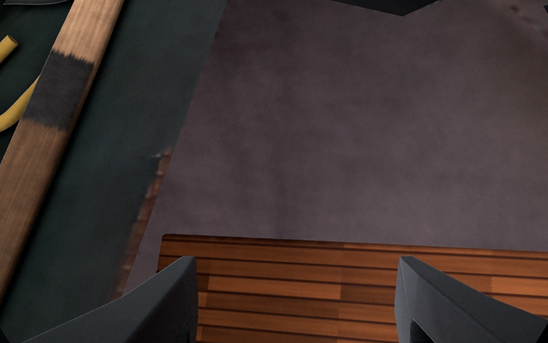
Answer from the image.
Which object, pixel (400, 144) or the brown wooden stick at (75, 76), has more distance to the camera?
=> Pixel (400, 144) lies farther out.
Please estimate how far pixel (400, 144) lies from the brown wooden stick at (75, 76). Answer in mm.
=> I get 819 millimetres.
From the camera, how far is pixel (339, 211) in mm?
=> It's roughly 1077 millimetres from the lens.
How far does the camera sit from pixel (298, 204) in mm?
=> I'd say 1101 millimetres.
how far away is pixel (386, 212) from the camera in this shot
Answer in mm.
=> 1055 millimetres from the camera.
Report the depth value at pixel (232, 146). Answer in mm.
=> 1173 millimetres, roughly.
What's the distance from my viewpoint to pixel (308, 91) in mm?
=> Roughly 1168 millimetres.
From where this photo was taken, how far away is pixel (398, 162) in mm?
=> About 1077 millimetres.
